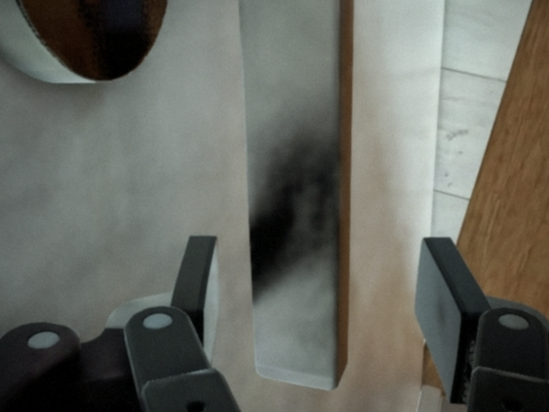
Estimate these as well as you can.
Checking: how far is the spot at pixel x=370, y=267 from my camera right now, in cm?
57.0 cm.

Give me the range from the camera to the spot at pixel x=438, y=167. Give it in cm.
108.8 cm.

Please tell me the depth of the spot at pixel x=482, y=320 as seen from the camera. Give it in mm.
119 mm.

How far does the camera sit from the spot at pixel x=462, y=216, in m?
1.102 m.

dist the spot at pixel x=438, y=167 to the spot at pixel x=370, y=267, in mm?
564 mm.

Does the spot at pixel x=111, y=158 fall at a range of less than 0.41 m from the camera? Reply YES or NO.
YES.

